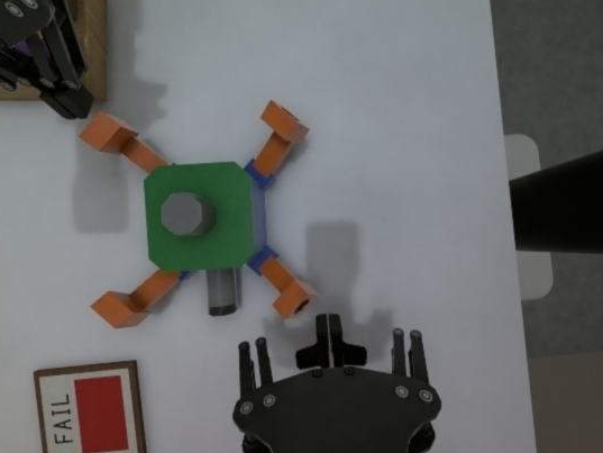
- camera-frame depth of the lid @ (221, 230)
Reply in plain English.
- Estimated at 16.3 cm.
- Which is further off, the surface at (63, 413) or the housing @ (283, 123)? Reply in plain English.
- The surface at (63, 413), I'd say.
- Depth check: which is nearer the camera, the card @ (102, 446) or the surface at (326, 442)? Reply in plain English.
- The closer one is the surface at (326, 442).
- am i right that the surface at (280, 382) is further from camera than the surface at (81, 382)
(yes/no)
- No
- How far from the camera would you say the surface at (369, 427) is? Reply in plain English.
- 8.9 cm.
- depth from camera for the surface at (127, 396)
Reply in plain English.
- Estimated at 20.6 cm.
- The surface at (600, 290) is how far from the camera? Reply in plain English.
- The camera is 84.9 cm from the surface at (600, 290).
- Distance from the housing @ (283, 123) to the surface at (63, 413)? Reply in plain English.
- The distance is about 29.7 cm.
